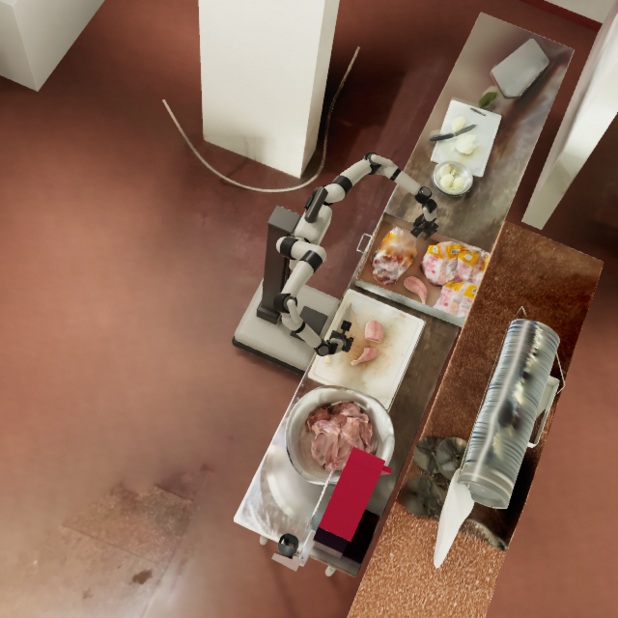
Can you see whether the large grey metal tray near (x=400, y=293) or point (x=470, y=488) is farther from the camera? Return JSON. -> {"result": "large grey metal tray near (x=400, y=293)"}
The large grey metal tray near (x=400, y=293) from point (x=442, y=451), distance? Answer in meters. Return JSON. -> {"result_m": 0.92}
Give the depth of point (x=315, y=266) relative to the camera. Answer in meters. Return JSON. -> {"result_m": 3.98}
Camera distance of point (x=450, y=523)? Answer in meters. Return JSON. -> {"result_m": 3.64}
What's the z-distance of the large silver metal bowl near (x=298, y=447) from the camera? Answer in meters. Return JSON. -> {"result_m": 4.13}
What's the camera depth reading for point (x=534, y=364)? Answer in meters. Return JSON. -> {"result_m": 3.81}
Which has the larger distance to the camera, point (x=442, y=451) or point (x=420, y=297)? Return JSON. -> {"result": "point (x=420, y=297)"}
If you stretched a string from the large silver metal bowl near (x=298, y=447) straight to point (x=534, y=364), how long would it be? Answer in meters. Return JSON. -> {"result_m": 1.10}
